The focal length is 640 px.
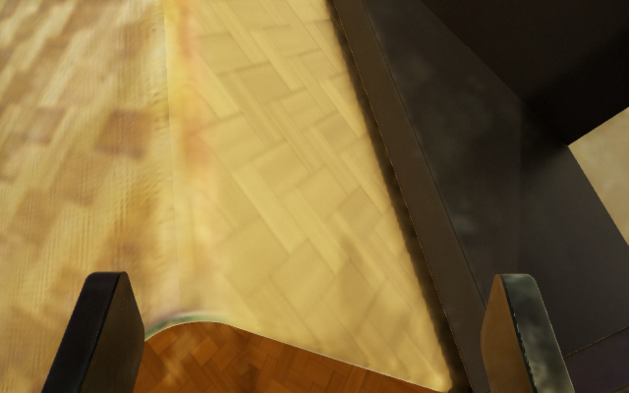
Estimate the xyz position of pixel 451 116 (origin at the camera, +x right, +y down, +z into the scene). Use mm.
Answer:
(76, -45, 355)

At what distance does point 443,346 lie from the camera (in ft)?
0.824

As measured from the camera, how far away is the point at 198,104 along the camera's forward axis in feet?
0.705

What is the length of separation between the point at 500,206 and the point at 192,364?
13.63 inches

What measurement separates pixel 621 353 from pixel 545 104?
461 millimetres

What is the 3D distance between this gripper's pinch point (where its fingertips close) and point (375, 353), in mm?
89

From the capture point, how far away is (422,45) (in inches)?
15.85

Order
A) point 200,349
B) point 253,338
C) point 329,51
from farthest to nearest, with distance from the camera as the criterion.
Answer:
1. point 253,338
2. point 200,349
3. point 329,51

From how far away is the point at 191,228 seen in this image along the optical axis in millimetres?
180

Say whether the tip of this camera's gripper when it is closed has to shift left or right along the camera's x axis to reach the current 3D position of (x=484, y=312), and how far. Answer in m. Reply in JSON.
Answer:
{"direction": "right", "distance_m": 0.062}

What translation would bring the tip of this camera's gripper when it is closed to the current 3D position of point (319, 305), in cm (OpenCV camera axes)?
(0.3, 1.8, 7.0)

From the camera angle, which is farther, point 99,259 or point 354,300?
point 354,300

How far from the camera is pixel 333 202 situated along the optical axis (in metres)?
0.249

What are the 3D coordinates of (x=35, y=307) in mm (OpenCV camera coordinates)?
(-92, 36, 211)

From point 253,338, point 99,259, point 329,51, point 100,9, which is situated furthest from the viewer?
point 253,338

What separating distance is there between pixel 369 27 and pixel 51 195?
18.3cm

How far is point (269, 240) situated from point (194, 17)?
0.101 metres

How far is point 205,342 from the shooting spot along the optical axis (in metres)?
0.593

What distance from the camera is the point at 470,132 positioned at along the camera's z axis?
1.206 ft

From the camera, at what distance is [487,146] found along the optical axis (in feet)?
1.248

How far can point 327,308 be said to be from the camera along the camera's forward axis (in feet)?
0.667

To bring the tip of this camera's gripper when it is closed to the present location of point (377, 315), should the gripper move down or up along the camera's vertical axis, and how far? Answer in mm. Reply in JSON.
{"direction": "down", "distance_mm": 26}

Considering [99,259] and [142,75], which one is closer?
[99,259]

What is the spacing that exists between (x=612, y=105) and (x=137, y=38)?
53.3 cm

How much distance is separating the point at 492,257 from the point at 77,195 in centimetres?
16.6

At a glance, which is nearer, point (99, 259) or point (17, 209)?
point (99, 259)

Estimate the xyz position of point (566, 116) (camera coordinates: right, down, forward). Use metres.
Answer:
(0.249, -0.079, 0.631)
